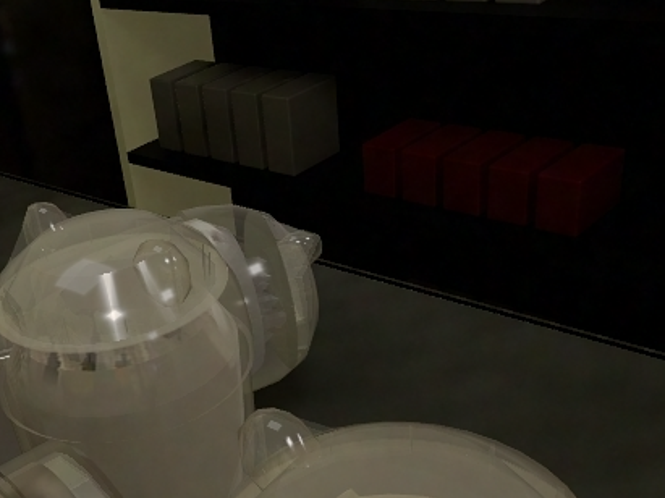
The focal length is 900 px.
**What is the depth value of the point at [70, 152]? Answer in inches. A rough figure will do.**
42

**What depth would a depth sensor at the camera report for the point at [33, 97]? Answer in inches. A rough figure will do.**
39

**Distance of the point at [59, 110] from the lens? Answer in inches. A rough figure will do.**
41

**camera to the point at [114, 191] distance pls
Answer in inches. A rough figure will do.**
44

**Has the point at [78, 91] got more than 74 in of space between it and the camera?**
No

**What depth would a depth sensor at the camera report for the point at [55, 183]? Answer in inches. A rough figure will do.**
41

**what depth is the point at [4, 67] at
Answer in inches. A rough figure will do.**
38

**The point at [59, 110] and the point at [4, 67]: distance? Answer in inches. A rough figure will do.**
3

